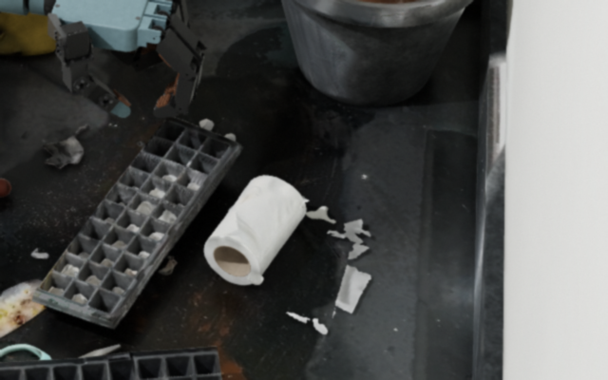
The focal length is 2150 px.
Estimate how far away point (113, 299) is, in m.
2.107
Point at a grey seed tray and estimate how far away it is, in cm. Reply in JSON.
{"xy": [179, 147], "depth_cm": 225.7}
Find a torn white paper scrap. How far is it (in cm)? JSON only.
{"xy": [358, 279], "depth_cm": 218.5}
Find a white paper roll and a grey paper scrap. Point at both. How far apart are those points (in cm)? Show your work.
White paper roll: at (230, 245), depth ~ 214.1 cm
Grey paper scrap: at (70, 145), depth ~ 229.2 cm
Offset in the image plane ~ 20.3 cm
Depth offset = 229.2 - 214.1 = 15.1 cm
Straight-line distance = sqrt(offset in the image plane**2 + depth offset**2) = sqrt(20.3**2 + 15.1**2) = 25.3 cm
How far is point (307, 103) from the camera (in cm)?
237.3
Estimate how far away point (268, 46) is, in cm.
243.6
